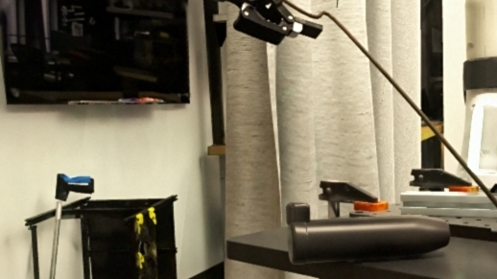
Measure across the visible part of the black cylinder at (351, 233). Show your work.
True size ≈ 15.3 cm
Opposite edges: (286, 233), (449, 233)
Size in pixels = 449 - 286 = 163 px
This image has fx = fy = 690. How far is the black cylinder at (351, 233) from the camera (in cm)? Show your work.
Distance = focal length × true size / size in pixels = 690 × 15.3 / 163 = 64.8 cm
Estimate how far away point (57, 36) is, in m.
2.344
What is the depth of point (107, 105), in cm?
266.2
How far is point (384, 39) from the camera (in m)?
1.484
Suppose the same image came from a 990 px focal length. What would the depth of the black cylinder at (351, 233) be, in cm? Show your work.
Distance = focal length × true size / size in pixels = 990 × 15.3 / 163 = 92.9 cm
